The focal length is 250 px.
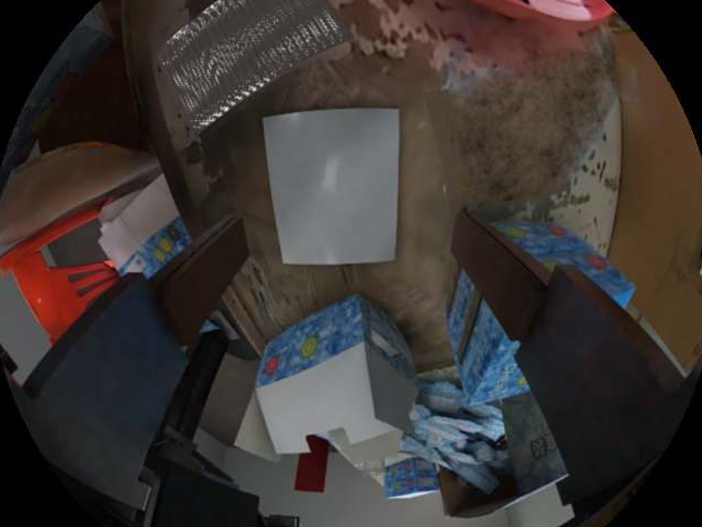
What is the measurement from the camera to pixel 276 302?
378mm

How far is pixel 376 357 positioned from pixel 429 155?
0.249m

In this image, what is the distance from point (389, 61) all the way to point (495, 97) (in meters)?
0.135

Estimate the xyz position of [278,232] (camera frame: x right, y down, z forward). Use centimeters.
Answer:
(-9.4, -4.0, 31.5)

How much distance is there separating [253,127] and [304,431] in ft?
1.285

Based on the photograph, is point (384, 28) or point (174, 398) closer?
point (384, 28)

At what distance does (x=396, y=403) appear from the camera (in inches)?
9.99

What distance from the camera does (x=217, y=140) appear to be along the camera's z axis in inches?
9.87

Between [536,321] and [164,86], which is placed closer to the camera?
[536,321]

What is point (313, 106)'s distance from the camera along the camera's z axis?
0.780 feet

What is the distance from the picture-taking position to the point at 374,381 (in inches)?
9.56

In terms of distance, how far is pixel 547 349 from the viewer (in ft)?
0.122

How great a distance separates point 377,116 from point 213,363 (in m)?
1.037

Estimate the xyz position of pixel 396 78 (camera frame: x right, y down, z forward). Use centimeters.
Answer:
(5.0, -20.3, 22.1)

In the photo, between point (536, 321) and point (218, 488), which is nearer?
point (536, 321)

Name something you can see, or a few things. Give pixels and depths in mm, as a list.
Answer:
- ridged plastic sheet (200, 88): 198 mm
- white sheet (309, 179): 274 mm
- blue packet (454, 436): 477 mm
- blue cardboard box (364, 405): 260 mm
- orange plastic seat (72, 305): 331 mm

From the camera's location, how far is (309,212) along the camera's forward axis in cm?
29.5

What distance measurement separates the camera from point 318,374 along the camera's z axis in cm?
30.2
